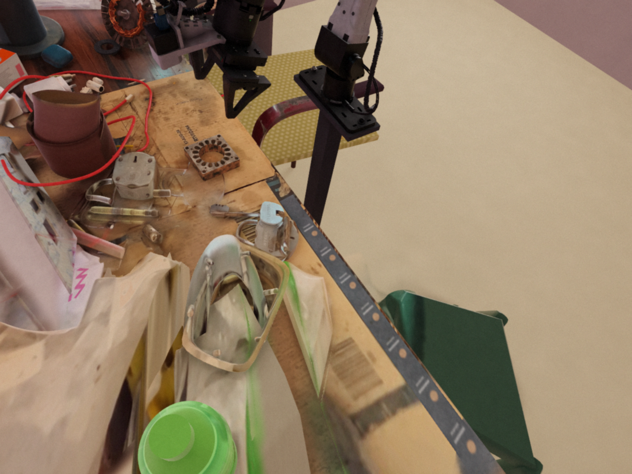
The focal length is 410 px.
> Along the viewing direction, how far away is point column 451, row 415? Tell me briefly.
55.0 cm or so.
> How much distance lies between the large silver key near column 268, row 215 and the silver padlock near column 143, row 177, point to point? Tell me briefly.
20.9 cm
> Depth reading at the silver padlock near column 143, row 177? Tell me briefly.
65.6 cm from the camera.
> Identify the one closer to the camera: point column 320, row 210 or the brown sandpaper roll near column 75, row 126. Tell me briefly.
That's the brown sandpaper roll near column 75, row 126.
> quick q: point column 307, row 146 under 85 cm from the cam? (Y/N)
N
